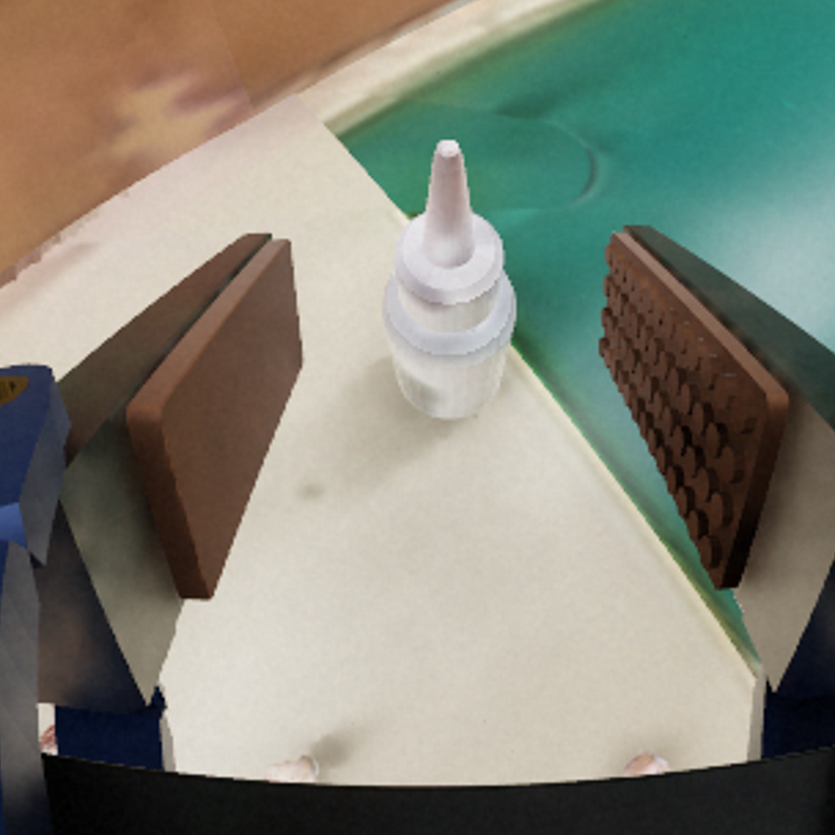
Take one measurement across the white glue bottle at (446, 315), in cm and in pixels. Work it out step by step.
True span ≈ 2.3 cm
Opposite edges: (382, 315), (515, 315)
Span in pixels = 515 − 382 = 133 px
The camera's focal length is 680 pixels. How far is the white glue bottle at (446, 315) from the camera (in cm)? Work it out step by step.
Depth = focal length × true span ÷ span in pixels = 680 × 2.3 ÷ 133 = 11.8 cm
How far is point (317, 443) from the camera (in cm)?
15.7
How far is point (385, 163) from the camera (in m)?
0.173
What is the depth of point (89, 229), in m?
0.173
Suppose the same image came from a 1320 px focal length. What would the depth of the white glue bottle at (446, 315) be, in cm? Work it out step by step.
Depth = focal length × true span ÷ span in pixels = 1320 × 2.3 ÷ 133 = 22.8 cm
